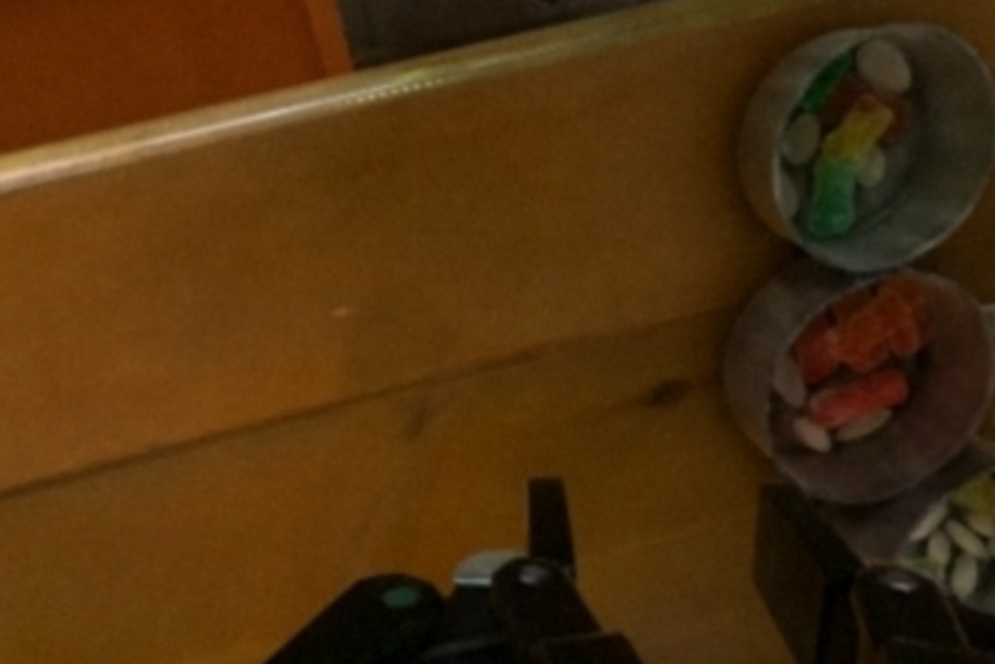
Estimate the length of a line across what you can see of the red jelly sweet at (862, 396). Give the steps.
Physical span ≈ 3.3 cm
Edge pixels: (806, 416), (905, 382)
Span in pixels = √((905 − 806)² + (416 − 382)²) = 105 px
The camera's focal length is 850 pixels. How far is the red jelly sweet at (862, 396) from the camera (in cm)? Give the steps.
Distance from the camera = focal length × physical span ÷ span in pixels = 850 × 3.3 ÷ 105 = 26.7 cm
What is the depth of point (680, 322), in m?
0.257
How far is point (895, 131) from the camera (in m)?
0.238
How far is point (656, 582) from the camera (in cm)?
29.0
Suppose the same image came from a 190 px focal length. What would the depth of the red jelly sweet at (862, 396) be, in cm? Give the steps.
Distance from the camera = focal length × physical span ÷ span in pixels = 190 × 3.3 ÷ 105 = 6.0 cm
